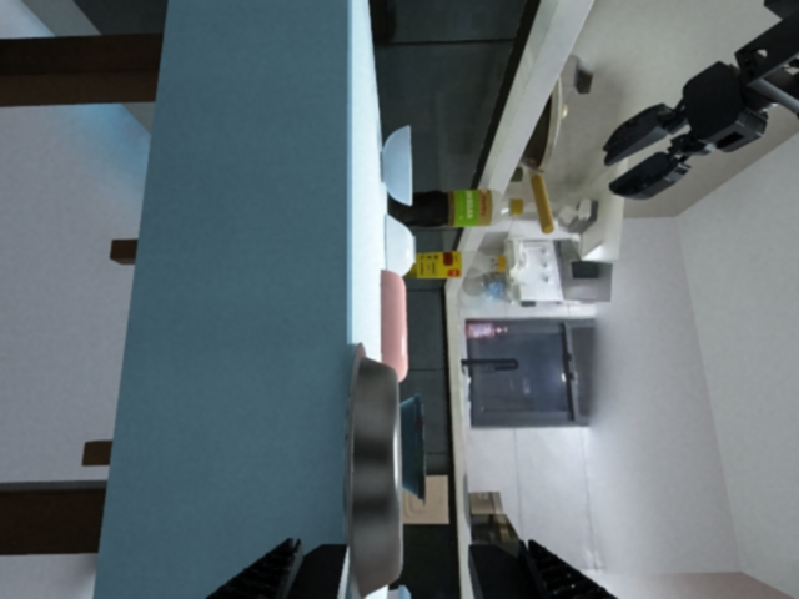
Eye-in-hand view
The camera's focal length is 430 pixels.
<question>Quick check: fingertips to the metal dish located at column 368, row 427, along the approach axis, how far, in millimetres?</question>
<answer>31</answer>
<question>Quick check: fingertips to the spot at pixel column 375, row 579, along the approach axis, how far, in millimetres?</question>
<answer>20</answer>
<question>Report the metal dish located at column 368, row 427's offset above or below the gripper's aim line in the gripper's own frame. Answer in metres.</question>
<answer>up 0.030</answer>
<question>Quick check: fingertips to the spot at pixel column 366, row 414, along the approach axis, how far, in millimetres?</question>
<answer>34</answer>
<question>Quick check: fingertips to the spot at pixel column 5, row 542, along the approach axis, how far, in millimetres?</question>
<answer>88</answer>
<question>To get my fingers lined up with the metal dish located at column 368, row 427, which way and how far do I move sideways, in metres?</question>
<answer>left 0.015</answer>
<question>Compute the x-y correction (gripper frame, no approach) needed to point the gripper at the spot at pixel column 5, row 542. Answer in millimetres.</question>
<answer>left 226, down 67</answer>
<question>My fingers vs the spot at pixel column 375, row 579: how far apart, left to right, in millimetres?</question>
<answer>left 13</answer>
